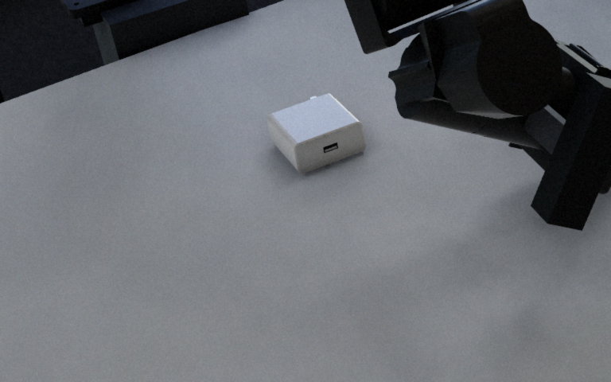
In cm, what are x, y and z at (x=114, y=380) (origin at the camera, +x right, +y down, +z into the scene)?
(-12.3, 12.2, 76.8)

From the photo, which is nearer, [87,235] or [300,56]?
[87,235]

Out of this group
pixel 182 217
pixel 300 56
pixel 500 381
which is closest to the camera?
pixel 500 381

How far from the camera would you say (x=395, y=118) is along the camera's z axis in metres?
0.988

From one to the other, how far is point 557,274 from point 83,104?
515mm

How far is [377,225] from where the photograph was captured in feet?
2.832

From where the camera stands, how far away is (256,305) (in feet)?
2.652

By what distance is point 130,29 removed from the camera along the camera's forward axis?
1.179m

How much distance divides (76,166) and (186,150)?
95mm

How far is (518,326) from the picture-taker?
74.4 centimetres

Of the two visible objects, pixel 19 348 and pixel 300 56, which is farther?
pixel 300 56

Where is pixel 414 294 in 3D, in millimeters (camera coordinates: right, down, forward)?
(72, 68, 789)

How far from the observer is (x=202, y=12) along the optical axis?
119.9 centimetres

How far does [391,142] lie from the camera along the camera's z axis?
0.957 m

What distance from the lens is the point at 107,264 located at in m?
0.881

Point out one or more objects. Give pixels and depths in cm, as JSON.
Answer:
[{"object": "white charger", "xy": [334, 130], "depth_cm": 93.2}]

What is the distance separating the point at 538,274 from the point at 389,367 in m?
0.125

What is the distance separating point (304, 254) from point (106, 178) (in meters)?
0.222
